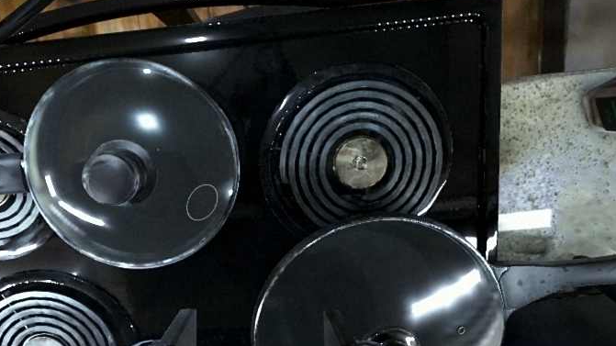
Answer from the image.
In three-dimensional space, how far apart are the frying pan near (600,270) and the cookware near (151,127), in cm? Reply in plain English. They're about 44.9 cm apart.
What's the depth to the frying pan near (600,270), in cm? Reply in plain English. That's 29.6 cm.
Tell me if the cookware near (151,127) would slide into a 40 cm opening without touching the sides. yes
